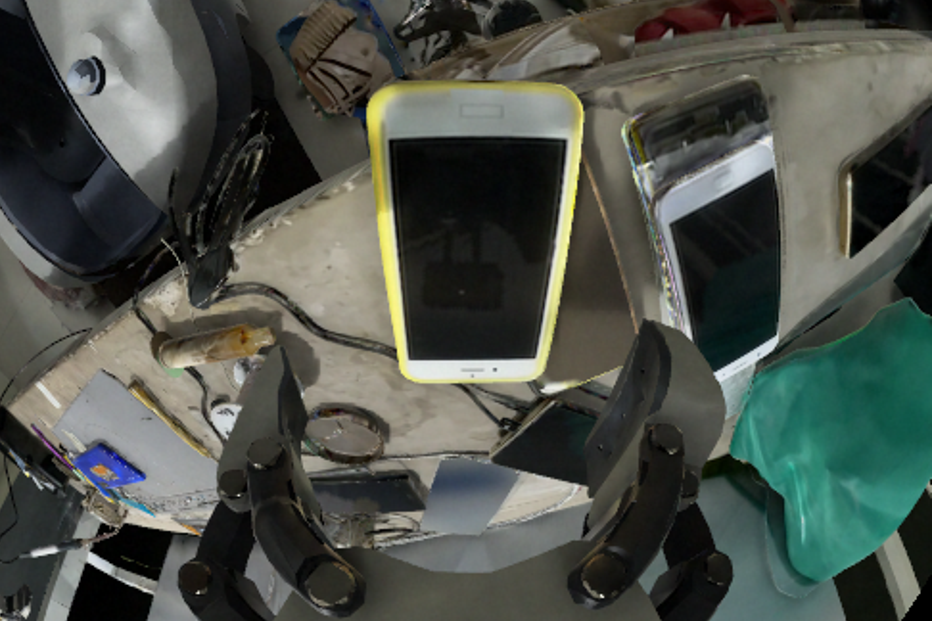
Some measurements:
From the wrist camera, does the gold edged phone at 860,213 show up left or right of the gripper? In the photo, the gold edged phone at 860,213 is found to the right of the gripper.
From the wrist camera, does the white smartphone at 743,227 show up left or right of the gripper? In the photo, the white smartphone at 743,227 is found to the right of the gripper.
From the wrist camera, does point 752,269 show up left or right of the gripper? In the photo, point 752,269 is found to the right of the gripper.
